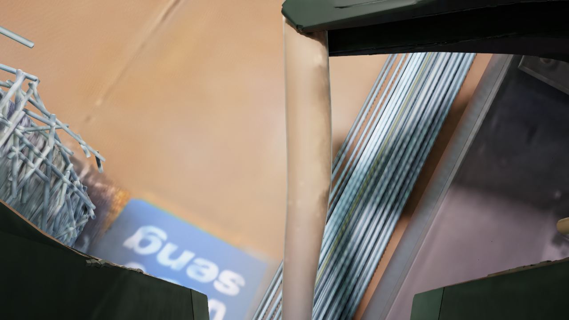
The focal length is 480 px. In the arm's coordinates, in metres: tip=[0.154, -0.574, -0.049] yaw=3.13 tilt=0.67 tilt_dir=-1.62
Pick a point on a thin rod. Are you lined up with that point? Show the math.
Thin rod: pixel (366, 194)
Spot straight below the gripper: (300, 288)
Error right in the image ≈ 0.045 m
Error up in the image ≈ 0.054 m
Image right, in the arm's axes = (cos(yaw), sin(yaw)) = (cos(3.13), sin(3.13)) = (-1.000, 0.012)
Image up, in the arm's axes = (-sin(yaw), cos(yaw)) = (-0.012, -1.000)
Move = error right · image right + error up · image up = 0.045 · (-1.000, 0.012) + 0.054 · (-0.012, -1.000) = (-0.046, -0.053) m
Target = tip + move = (0.154, -0.574) + (-0.046, -0.053) = (0.108, -0.627) m
Length of the move = √((-0.046)² + (-0.053)²) = 0.070 m
Lined up (within 0.02 m)? 0.070 ≥ 0.02, so no
